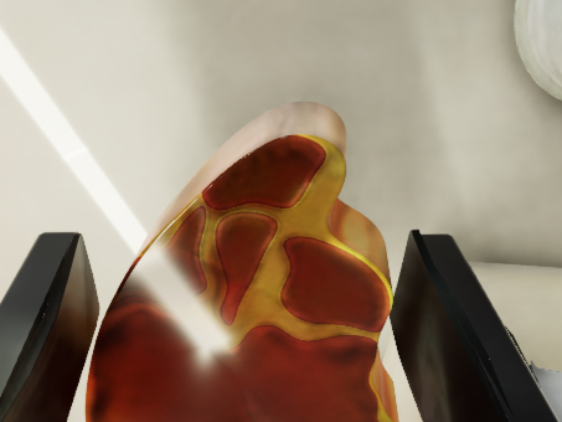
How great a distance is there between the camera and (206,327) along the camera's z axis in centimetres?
8.1

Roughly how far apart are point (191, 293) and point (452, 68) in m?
0.08

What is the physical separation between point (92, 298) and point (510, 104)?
10.3 centimetres

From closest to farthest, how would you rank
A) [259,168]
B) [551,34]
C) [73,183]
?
1. [259,168]
2. [551,34]
3. [73,183]

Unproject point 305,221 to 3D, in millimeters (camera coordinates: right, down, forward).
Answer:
(3, 1, 69)

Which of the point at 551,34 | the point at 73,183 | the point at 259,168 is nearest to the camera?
the point at 259,168

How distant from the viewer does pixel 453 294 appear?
7.1 centimetres

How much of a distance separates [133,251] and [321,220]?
3.37 inches

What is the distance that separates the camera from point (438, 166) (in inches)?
5.01

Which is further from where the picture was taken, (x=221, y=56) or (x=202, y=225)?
(x=221, y=56)

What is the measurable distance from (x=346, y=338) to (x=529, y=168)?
2.99 inches

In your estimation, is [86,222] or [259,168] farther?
[86,222]

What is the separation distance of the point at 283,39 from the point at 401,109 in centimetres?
3.4

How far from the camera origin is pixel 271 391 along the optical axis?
0.09m

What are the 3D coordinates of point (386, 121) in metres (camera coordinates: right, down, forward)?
(0.026, -0.022, 0.119)

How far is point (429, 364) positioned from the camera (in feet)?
0.25

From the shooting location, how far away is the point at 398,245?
0.14m

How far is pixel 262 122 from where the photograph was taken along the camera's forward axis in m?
0.07

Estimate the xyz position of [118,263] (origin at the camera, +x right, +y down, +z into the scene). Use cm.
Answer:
(-4.9, 1.6, 14.1)

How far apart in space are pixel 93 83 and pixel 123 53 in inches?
0.42

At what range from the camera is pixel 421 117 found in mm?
119

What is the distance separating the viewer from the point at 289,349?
0.282 ft

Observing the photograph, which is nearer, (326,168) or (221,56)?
(326,168)
